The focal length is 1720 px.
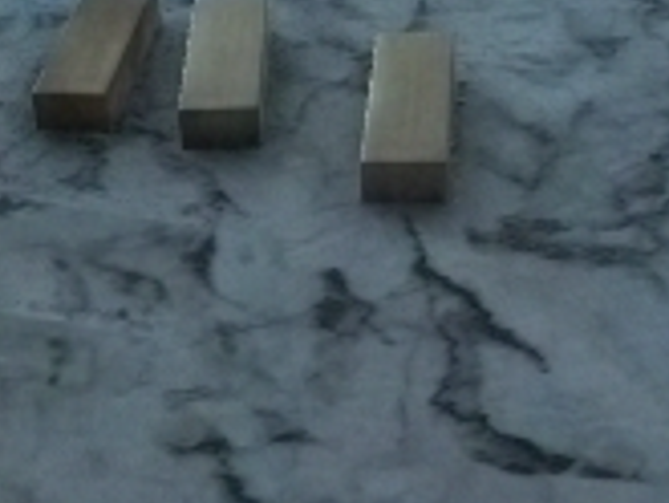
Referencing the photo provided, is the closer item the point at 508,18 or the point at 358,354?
the point at 358,354

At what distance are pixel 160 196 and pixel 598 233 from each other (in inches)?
5.14

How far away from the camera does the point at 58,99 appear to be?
1.799ft

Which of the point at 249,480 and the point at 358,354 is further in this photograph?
the point at 358,354

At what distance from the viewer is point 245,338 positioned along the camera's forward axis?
0.47m

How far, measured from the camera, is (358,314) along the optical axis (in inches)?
18.73

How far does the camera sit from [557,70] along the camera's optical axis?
0.57 m

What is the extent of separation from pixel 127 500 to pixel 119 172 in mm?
146

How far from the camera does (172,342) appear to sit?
0.47 metres

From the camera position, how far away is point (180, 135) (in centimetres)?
55.2

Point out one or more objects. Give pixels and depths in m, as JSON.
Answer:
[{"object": "wooden block", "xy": [83, 87], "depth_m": 0.550}]

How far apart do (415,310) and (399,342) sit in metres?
0.01

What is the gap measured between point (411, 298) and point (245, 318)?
46 millimetres

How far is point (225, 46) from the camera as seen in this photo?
1.855 feet

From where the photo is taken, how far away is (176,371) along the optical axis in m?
0.46

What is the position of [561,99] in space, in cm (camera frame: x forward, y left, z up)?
(55.7, -7.1, 4.8)

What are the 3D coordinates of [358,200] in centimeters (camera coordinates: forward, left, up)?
(51.9, -0.7, 1.5)

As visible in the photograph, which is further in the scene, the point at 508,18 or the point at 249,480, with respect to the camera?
the point at 508,18
